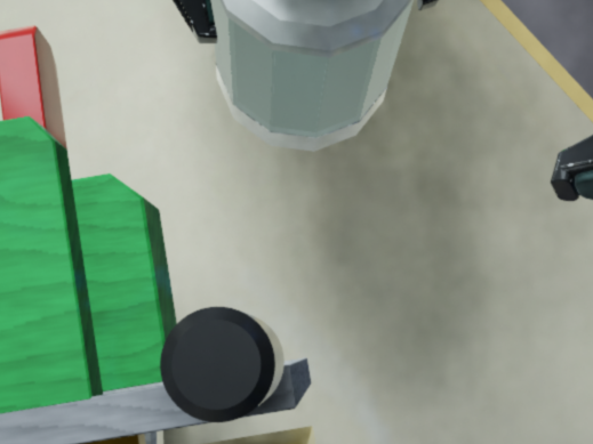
Would you say the spot at (333, 49) or the spot at (57, 304) is farther from the camera?
Answer:
the spot at (333, 49)
Would you say the spot at (509, 247) or the spot at (54, 268) is farther from the camera?
Answer:
the spot at (509, 247)
Would you say the spot at (182, 401) or the spot at (81, 47) is farther from the camera?
Answer:
the spot at (81, 47)
In this picture, how far from the camera is the spot at (541, 389)? Use cm.
Answer:
34.2 centimetres
